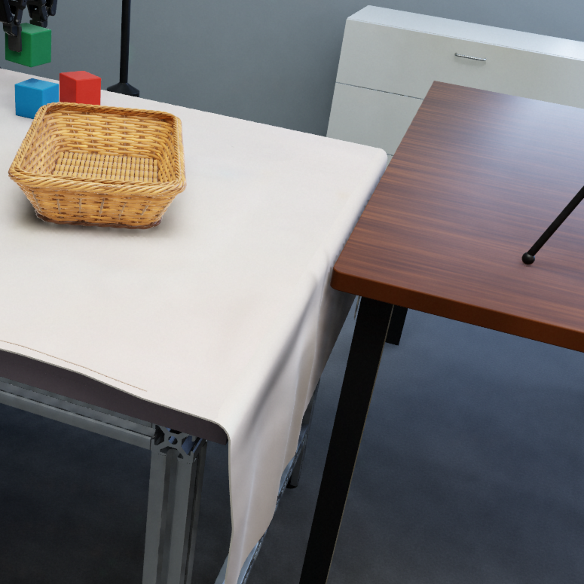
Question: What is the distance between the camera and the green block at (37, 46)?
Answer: ~113.7 cm

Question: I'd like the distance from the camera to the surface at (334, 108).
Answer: ~286.4 cm

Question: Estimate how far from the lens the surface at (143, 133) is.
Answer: ~107.5 cm

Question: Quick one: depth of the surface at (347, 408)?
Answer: ~103.5 cm

